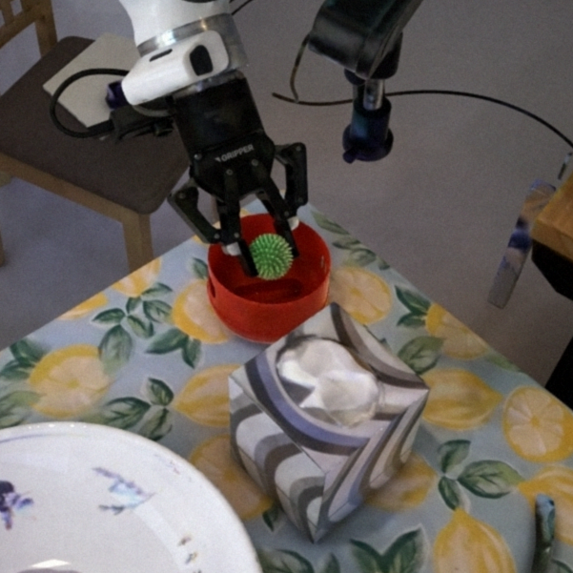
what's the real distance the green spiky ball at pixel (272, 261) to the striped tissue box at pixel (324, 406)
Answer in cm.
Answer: 18.9 centimetres.
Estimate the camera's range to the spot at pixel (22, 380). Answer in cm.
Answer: 74.5 centimetres.
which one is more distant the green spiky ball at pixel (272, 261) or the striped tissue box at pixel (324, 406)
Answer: The green spiky ball.
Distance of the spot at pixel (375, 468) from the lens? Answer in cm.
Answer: 64.1 centimetres.
